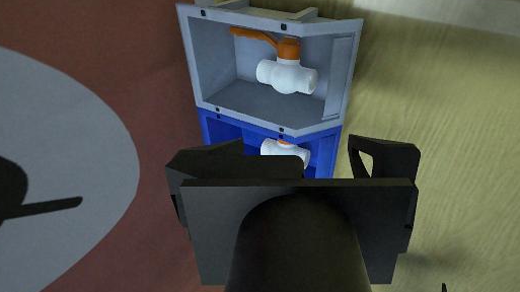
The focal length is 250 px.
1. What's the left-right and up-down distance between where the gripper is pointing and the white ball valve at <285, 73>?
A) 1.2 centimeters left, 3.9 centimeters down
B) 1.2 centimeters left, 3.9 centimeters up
B
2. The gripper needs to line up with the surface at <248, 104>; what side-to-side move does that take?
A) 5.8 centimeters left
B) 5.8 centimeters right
A
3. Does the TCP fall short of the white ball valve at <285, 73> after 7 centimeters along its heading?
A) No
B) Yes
B
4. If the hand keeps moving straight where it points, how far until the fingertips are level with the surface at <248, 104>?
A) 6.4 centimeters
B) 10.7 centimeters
B
